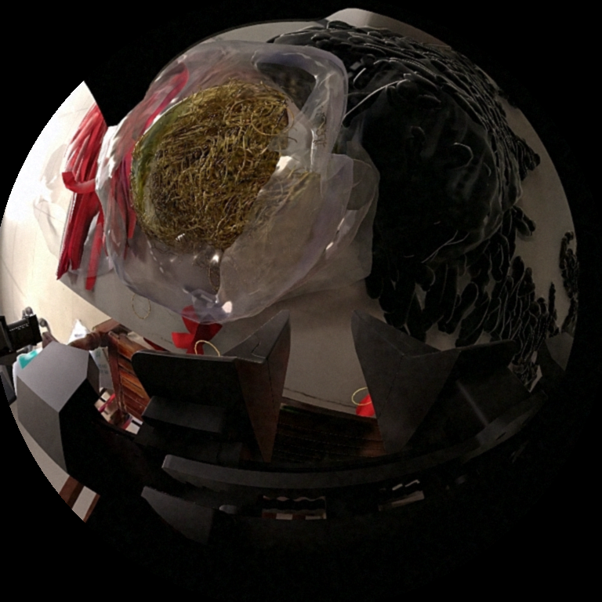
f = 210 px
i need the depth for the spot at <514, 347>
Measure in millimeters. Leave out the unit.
38
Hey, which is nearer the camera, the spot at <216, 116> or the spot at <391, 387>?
spot at <391, 387>
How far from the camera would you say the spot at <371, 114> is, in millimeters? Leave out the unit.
102
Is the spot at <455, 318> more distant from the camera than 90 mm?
Yes.
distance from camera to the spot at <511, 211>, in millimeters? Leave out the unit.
165
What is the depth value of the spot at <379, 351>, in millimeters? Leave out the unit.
77
